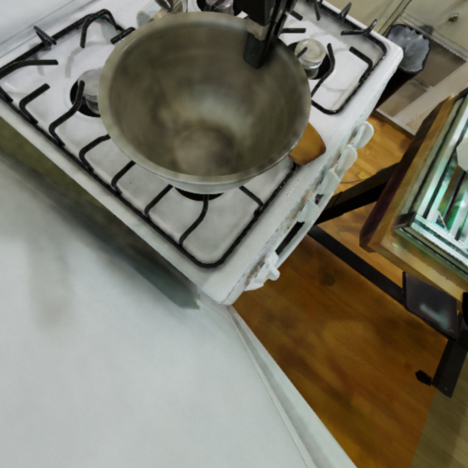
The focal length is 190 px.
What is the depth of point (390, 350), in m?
1.12
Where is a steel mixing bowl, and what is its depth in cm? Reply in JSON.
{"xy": [192, 120], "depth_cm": 25.0}
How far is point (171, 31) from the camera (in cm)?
17.9
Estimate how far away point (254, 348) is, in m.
0.41
